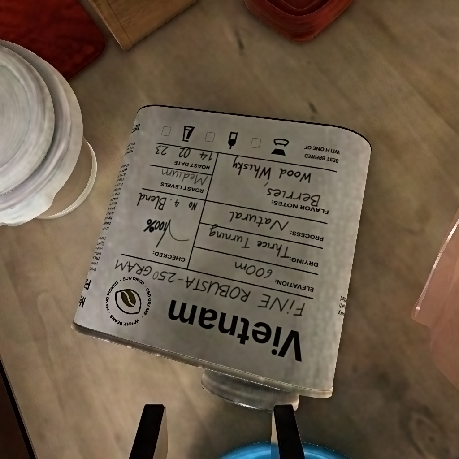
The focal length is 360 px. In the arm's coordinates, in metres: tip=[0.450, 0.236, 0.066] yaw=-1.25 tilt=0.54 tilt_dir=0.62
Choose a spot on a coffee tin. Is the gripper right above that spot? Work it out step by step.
Coffee tin: pixel (188, 248)
Where the gripper would land: (241, 391)
Offset right in the picture ≈ -0.012 m
Offset up in the picture ≈ 0.065 m
Picture right, in the arm's axes = (cos(yaw), sin(yaw)) = (cos(-1.25), sin(-1.25)) = (0.315, -0.949)
Picture up, in the arm's axes = (-sin(yaw), cos(yaw)) = (0.949, 0.315)
Move = offset right × picture right + offset up × picture up = -0.012 × (0.315, -0.949) + 0.065 × (0.949, 0.315) = (0.058, 0.032) m
Target = tip + move = (0.450, 0.236) + (0.058, 0.032) = (0.508, 0.268) m
Length of the move = √(0.058² + 0.032²) = 0.066 m
Lined up (within 0.02 m)? 0.066 ≥ 0.02, so no
